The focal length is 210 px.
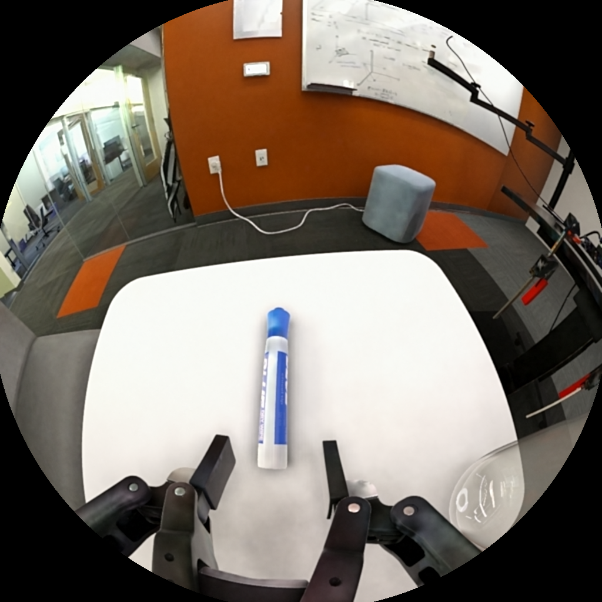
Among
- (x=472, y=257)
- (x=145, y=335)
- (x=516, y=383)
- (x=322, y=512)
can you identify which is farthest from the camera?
(x=472, y=257)

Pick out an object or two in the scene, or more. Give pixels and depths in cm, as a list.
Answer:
- blue-grey pouf (402, 221): 116.1 cm
- blue marker (271, 444): 10.5 cm

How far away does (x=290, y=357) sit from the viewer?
16.2cm

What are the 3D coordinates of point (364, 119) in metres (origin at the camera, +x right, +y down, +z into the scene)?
(0.432, -1.240, 1.042)

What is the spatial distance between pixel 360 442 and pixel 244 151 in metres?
1.493

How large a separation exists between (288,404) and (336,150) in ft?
5.169

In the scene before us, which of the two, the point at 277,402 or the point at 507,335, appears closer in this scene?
the point at 277,402

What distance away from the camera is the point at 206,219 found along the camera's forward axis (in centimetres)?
140.4

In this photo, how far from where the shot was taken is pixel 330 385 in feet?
0.485

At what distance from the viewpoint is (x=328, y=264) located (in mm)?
228

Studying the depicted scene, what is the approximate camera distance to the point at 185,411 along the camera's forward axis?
0.423 ft

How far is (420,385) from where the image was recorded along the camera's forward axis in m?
0.145

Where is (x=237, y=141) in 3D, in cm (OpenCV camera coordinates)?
(-39.6, -99.6, 103.7)

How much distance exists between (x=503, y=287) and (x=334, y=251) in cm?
137.9

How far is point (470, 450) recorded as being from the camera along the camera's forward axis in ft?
0.339

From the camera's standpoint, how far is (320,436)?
124mm

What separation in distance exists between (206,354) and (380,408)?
0.143m

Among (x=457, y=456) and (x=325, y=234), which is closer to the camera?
(x=457, y=456)
